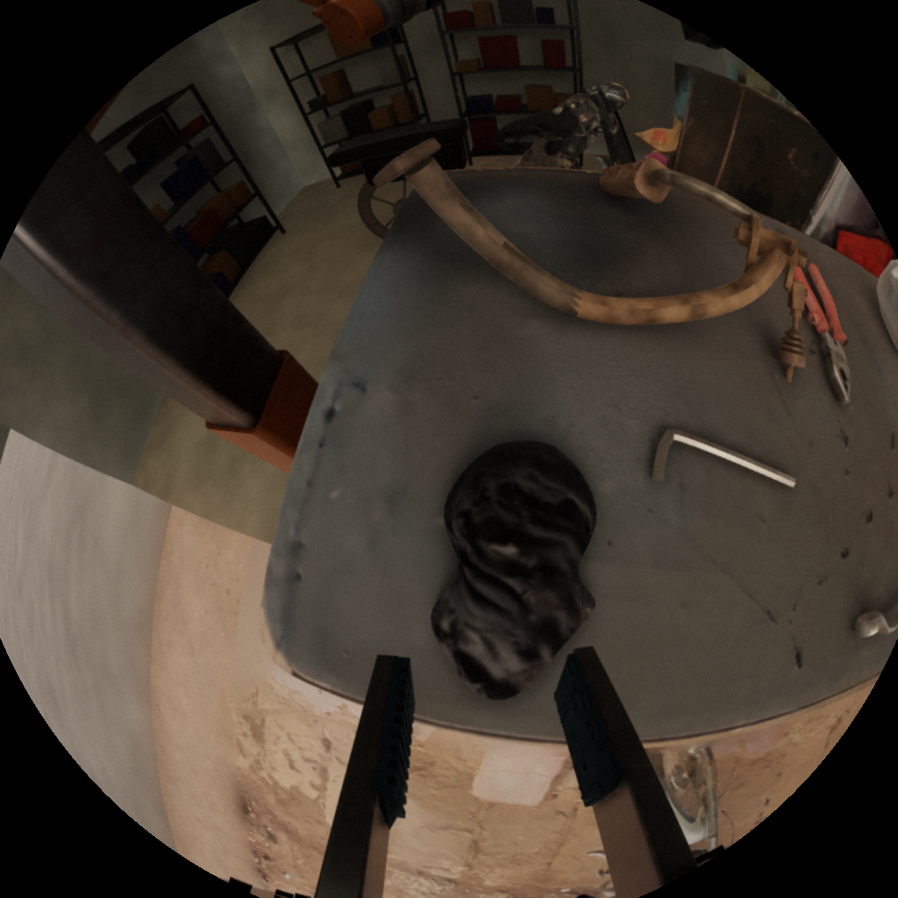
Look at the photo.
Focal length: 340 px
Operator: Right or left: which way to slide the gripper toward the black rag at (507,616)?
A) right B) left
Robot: A
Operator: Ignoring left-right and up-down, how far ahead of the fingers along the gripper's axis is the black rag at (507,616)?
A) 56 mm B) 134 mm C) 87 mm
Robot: A
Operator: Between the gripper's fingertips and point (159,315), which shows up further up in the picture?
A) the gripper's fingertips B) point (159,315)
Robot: B
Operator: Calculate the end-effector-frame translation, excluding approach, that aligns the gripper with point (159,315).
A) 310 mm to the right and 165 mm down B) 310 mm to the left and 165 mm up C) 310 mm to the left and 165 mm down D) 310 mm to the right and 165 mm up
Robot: B
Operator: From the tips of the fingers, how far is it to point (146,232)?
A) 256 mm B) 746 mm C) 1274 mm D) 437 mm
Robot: D
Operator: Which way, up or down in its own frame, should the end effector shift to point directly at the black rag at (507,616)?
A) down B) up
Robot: A
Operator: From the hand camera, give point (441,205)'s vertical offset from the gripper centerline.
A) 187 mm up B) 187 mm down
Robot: A
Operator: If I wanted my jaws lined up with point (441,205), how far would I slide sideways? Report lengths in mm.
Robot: 15 mm to the left.
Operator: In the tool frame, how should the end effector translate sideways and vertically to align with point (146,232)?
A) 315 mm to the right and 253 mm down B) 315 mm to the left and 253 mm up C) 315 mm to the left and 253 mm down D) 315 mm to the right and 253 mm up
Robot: B
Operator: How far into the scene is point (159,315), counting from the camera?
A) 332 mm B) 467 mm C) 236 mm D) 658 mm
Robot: C
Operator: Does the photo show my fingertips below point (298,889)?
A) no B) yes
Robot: A
